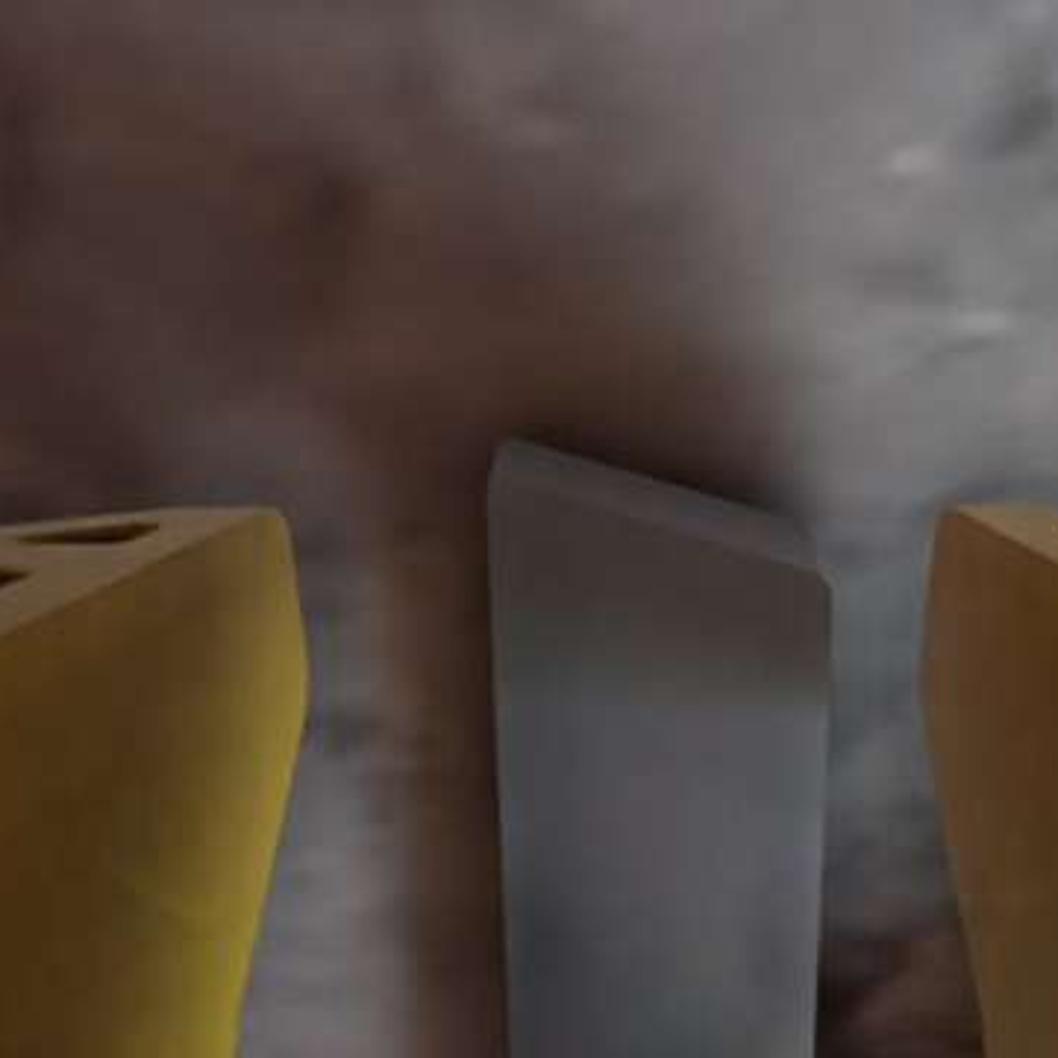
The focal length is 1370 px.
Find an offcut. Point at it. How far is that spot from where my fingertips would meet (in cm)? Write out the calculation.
Where the fingertips would meet: pixel (602, 591), depth ≈ 8.2 cm
Offcut: pixel (642, 891), depth ≈ 9.1 cm
Forward = object depth − fingertip depth = 9.1 − 8.2 = 0.9 cm
Right of the fingertips ≈ 0.2 cm
Down from the fingertips ≈ 2.0 cm
Distance = √(forward² + right² + down²) = √(0.9² + 0.2² + 2.0²) = 2.2 cm
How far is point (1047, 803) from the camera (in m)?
0.06
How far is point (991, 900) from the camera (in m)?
0.07
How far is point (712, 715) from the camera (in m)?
0.09
